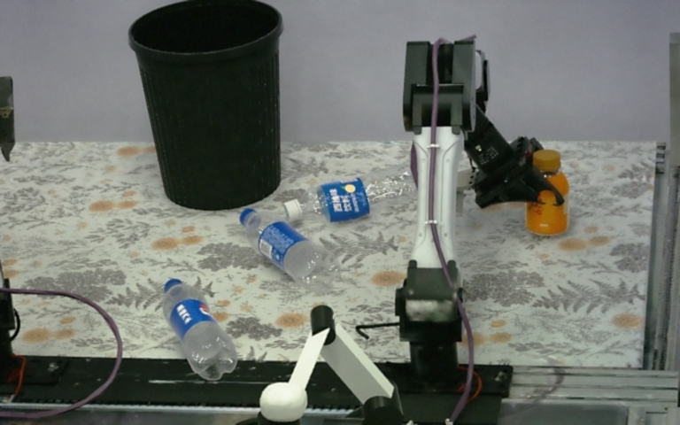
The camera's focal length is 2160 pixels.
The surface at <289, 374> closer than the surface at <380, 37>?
Yes.
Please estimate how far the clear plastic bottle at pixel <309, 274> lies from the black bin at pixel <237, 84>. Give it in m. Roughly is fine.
0.4 metres.
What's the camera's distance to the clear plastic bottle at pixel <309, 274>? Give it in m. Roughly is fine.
3.1 metres.
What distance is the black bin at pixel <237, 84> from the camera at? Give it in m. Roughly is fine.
3.3 metres.
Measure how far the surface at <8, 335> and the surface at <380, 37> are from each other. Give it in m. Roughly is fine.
0.9 metres.
